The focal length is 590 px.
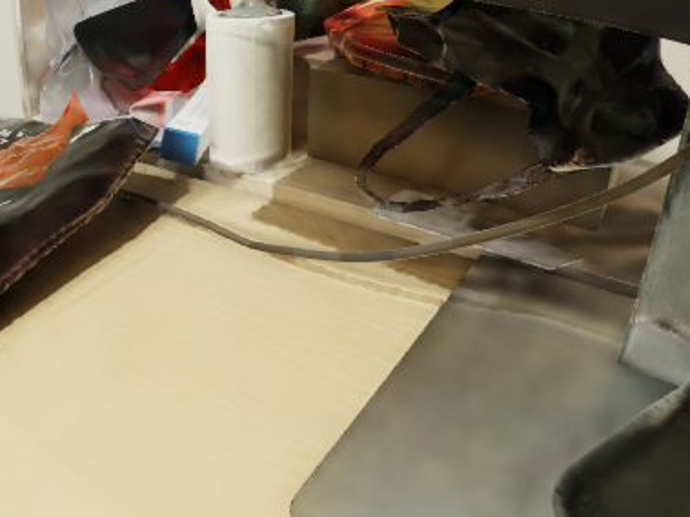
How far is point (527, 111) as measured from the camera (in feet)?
1.130

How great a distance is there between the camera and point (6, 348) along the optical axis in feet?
0.872

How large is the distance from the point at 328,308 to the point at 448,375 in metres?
0.080

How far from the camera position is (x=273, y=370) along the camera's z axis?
0.262 m

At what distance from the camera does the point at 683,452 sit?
5.85 inches

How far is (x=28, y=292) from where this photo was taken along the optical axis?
0.309 meters

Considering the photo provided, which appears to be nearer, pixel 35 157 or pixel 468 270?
pixel 468 270

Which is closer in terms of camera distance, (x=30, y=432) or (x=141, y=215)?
(x=30, y=432)

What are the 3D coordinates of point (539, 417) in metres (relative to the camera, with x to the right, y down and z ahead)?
(0.078, 0.066, 0.226)

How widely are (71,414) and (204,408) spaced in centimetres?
6.0

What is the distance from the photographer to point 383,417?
22.9 centimetres

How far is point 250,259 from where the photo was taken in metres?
0.345

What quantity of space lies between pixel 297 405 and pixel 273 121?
8.87 inches

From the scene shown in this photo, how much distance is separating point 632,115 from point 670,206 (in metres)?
0.052

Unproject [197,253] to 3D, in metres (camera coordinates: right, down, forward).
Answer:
(-0.089, -0.003, 0.349)

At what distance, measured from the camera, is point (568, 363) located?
0.837ft

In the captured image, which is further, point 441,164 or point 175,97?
point 175,97
